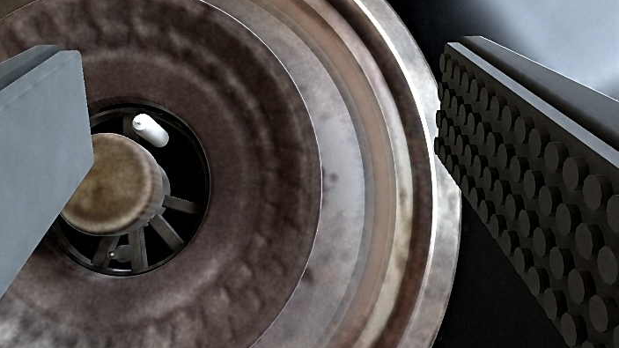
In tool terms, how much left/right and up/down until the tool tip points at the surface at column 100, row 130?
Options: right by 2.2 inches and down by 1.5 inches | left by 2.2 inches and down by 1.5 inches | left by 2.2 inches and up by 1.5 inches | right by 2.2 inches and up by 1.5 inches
left by 2.2 inches and down by 1.5 inches

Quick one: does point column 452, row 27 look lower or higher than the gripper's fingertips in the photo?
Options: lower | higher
higher

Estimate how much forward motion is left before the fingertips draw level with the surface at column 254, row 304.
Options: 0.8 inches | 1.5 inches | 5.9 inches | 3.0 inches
1.5 inches

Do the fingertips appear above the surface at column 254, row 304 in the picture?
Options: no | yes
yes

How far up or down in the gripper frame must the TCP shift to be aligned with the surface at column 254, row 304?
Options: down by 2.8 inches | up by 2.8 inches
down by 2.8 inches

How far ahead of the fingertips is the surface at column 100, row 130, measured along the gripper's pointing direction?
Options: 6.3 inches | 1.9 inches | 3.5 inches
3.5 inches

